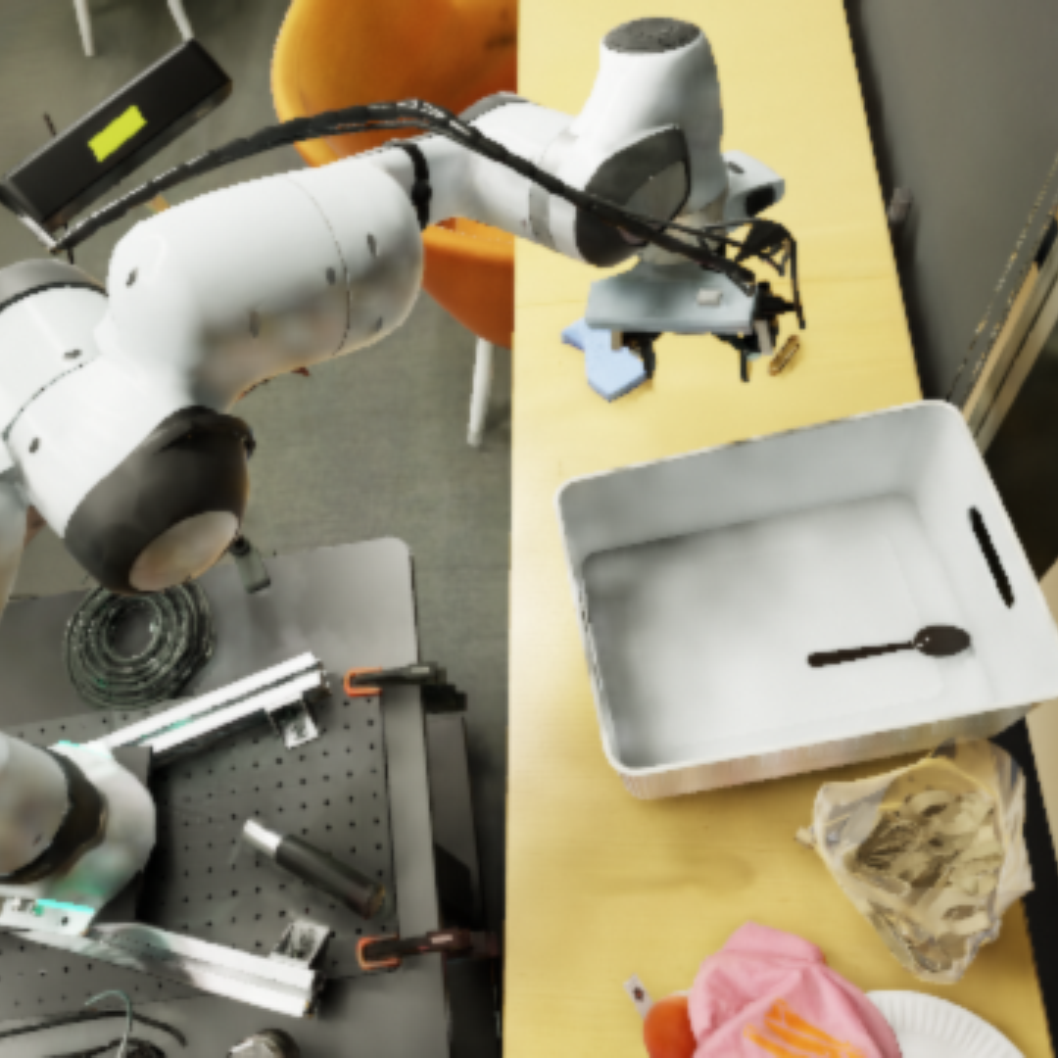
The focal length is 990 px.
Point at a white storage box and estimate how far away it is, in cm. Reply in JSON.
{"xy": [680, 683], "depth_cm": 99.8}
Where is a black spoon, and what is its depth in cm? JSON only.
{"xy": [941, 636], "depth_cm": 95.7}
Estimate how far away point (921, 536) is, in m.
1.026
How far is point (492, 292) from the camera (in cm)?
154.1
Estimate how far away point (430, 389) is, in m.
2.129
